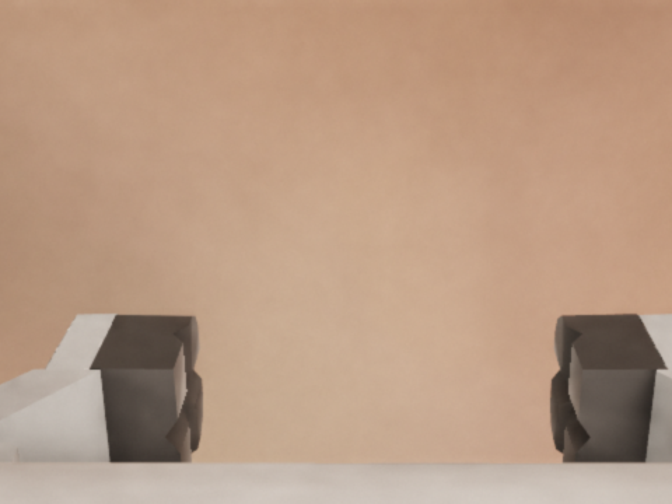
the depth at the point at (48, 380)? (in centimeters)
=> about 11.8 cm
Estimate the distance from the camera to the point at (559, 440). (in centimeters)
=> about 13.5 cm
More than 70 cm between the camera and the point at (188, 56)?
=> no
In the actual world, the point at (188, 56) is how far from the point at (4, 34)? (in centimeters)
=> about 6.0 cm
